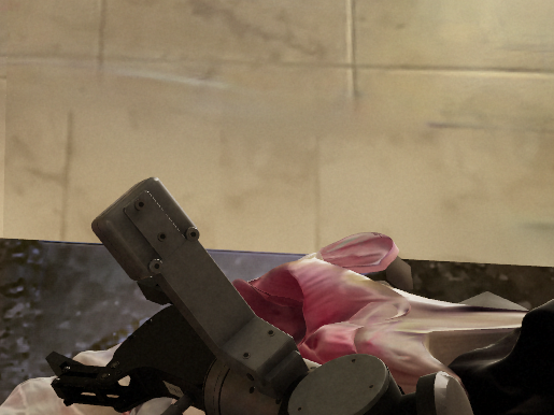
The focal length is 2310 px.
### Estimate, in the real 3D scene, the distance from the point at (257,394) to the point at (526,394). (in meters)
~0.36 m

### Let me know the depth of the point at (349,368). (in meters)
~1.25 m

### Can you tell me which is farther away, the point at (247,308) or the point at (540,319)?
The point at (540,319)

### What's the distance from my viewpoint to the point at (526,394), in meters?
~1.60 m

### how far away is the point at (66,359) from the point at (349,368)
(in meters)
~0.25 m

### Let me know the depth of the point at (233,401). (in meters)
~1.31 m

